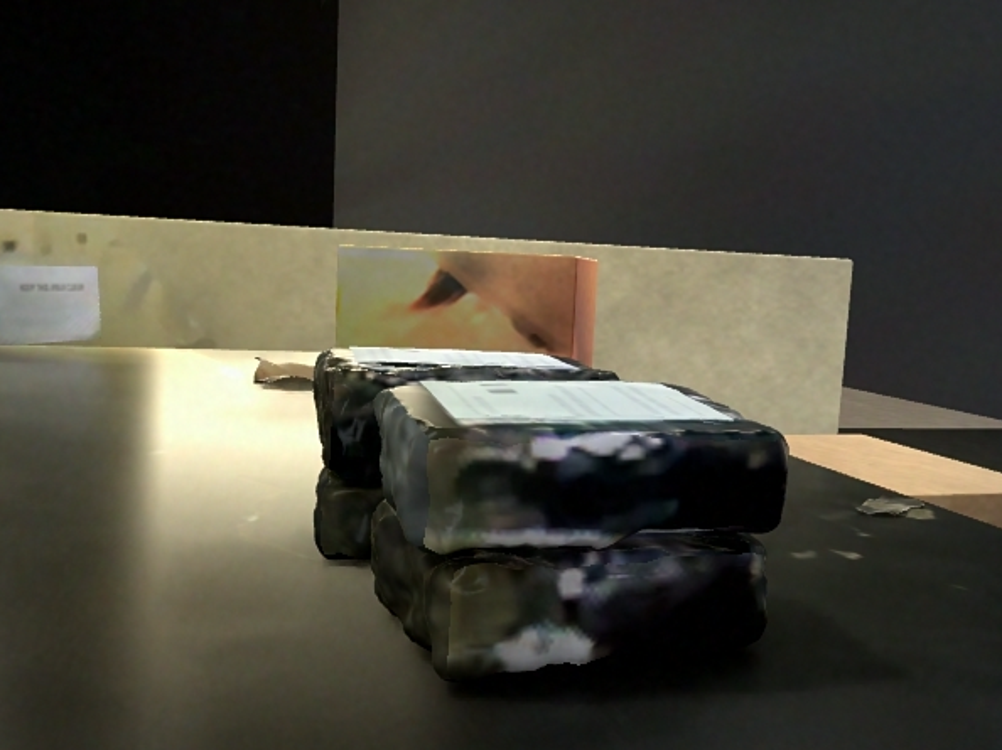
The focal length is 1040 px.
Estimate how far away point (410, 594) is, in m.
0.512
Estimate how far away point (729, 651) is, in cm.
52.8
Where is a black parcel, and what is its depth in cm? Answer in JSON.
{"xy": [586, 432], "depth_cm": 47.1}
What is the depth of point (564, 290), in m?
1.271
